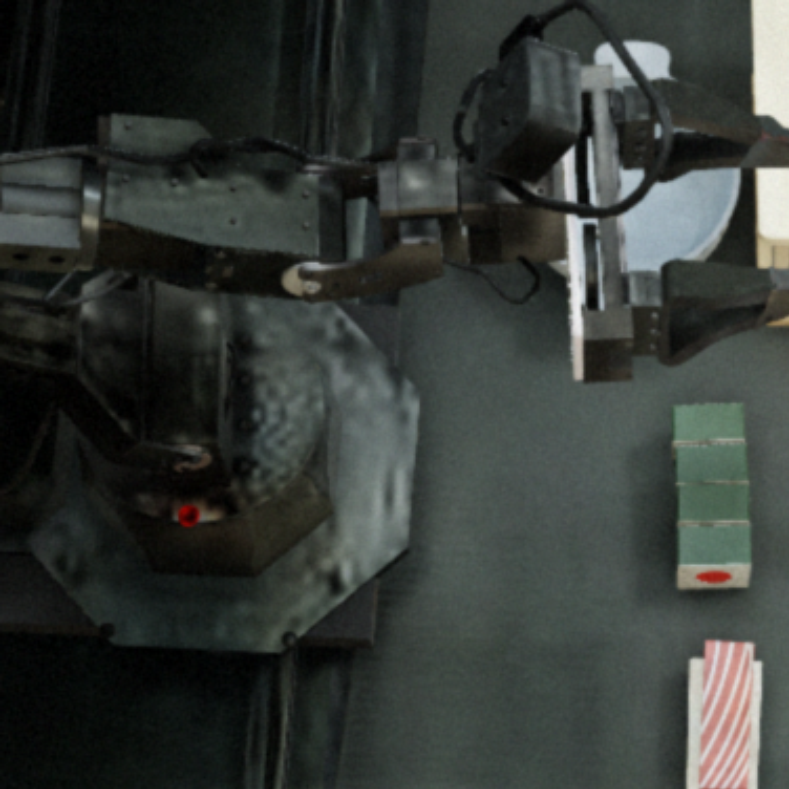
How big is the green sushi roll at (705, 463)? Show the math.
Actual size ≈ 3.6 cm
Opposite edges: (675, 463), (746, 463)
Size in the image = 746 − 675 = 71 px
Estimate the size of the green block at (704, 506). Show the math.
Actual size ≈ 3.7 cm
Opposite edges: (675, 506), (749, 506)
Size in the image = 749 − 675 = 74 px
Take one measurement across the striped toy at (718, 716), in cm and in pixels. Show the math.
Actual size ≈ 2.5 cm
Opposite edges: (701, 716), (751, 718)
Size in the image = √((751 − 701)² + (718 − 716)²) = 50 px
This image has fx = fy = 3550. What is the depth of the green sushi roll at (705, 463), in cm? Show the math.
Depth = focal length × actual size ÷ size in the image = 3550 × 3.6 ÷ 71 = 180.0 cm
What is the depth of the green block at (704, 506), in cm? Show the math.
Depth = focal length × actual size ÷ size in the image = 3550 × 3.7 ÷ 74 = 177.5 cm
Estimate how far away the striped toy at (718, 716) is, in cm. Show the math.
Depth = focal length × actual size ÷ size in the image = 3550 × 2.5 ÷ 50 = 177.5 cm
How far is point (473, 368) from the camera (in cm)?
186.7
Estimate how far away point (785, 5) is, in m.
1.817
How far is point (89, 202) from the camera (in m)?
1.540
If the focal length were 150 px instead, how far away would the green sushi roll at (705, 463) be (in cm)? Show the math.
Depth = focal length × actual size ÷ size in the image = 150 × 3.6 ÷ 71 = 7.6 cm
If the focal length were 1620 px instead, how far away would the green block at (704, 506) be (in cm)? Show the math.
Depth = focal length × actual size ÷ size in the image = 1620 × 3.7 ÷ 74 = 81.0 cm
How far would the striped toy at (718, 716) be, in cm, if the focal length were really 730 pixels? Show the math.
Depth = focal length × actual size ÷ size in the image = 730 × 2.5 ÷ 50 = 36.5 cm
